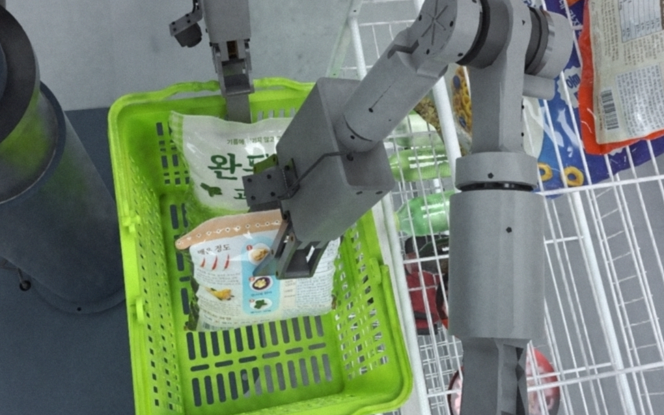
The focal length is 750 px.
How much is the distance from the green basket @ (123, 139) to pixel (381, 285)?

30.2 cm.

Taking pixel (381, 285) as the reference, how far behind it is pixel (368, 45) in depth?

94.5 cm.

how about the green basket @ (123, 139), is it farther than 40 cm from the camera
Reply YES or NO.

YES.

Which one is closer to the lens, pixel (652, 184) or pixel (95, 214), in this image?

Pixel (95, 214).

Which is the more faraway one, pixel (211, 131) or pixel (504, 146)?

Pixel (211, 131).

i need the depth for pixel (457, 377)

107.8 cm.

